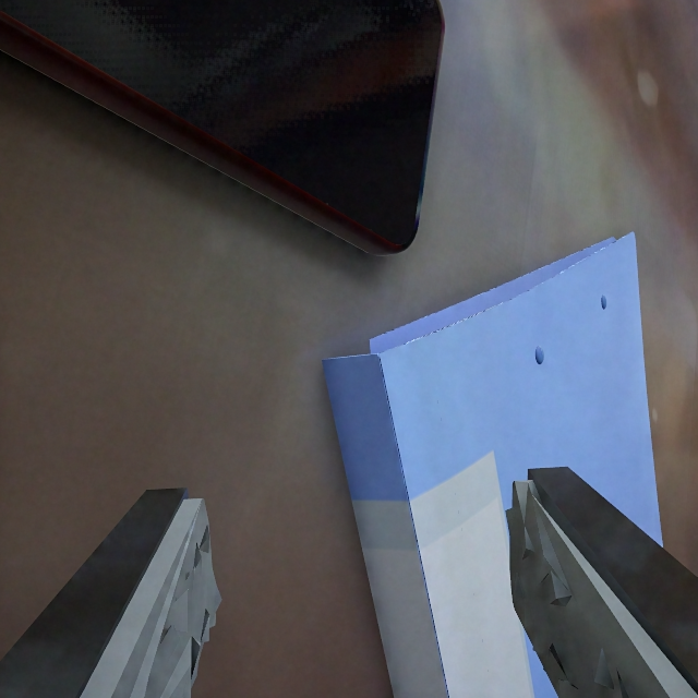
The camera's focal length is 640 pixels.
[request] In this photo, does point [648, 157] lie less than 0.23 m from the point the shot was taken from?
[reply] no
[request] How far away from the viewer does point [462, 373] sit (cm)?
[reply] around 19.1 cm
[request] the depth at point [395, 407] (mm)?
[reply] around 175 mm
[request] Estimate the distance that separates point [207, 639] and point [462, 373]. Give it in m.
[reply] around 0.139 m
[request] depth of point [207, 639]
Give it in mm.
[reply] around 62 mm
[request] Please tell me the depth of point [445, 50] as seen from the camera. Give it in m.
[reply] around 0.229 m
